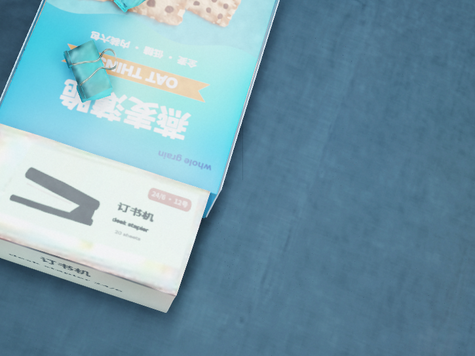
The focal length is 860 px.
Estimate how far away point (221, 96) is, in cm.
51.4
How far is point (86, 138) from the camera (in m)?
0.492
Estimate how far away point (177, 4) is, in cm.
53.1
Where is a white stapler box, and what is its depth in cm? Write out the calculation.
Position in the image: (118, 207)
Edge pixels: (58, 277), (99, 155)
Apparent size = sqrt((99 - 58)^2 + (277 - 155)^2) = 129 px
Physical size: about 7.8 cm
Depth = focal length * physical size / apparent size = 860 * 7.8 / 129 = 52.0 cm
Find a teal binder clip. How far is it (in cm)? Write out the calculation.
Position in the image: (88, 61)
Edge pixels: (85, 42), (105, 96)
Apparent size = sqrt((105 - 85)^2 + (96 - 42)^2) = 58 px
Physical size: about 3.4 cm
Depth = focal length * physical size / apparent size = 860 * 3.4 / 58 = 50.4 cm
